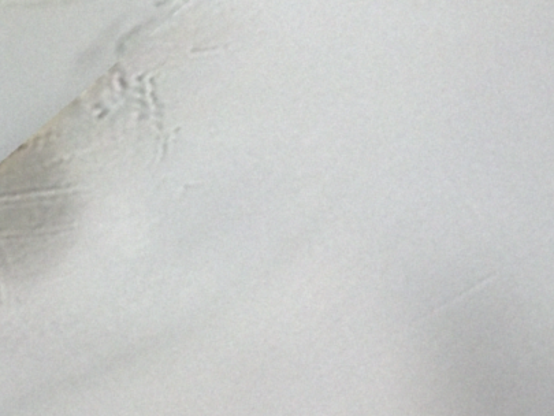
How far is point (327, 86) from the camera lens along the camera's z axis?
55.9cm

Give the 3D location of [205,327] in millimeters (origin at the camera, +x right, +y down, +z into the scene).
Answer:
(-10, 17, 552)

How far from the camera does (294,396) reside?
54.9 centimetres

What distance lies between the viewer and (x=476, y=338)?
552 millimetres

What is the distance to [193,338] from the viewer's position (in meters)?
0.55

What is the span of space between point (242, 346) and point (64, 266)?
0.03 meters

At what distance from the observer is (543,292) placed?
55.5 cm

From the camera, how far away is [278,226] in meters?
0.56

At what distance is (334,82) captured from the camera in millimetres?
559

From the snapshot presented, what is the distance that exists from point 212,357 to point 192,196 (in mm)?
23

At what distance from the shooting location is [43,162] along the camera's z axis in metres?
0.56

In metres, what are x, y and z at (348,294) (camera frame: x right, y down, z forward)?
(0.010, 0.012, 0.553)

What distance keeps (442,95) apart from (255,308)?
1.65 inches

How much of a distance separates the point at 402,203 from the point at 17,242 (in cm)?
5.6

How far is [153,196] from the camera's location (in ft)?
1.81

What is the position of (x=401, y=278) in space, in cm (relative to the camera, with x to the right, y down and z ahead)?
(1.8, 1.0, 55.4)

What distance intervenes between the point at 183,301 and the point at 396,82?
0.04 metres
